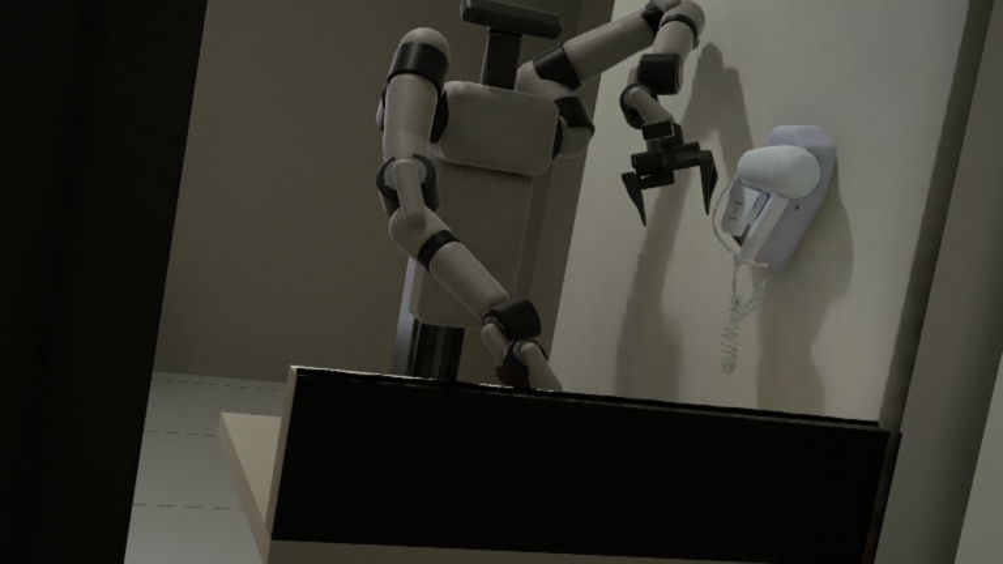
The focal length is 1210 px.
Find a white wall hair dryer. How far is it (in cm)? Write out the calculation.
Pixel: (767, 231)
Endpoints: (739, 260), (809, 125)
Size in the image = sqrt((809 - 739)**2 + (260 - 125)**2) = 152 px
True size ~ 22.1 cm
Depth = focal length * true size / size in the image = 1210 * 22.1 / 152 = 175.9 cm
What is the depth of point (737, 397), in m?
1.900
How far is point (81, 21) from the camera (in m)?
1.120
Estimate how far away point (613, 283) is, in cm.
235.6
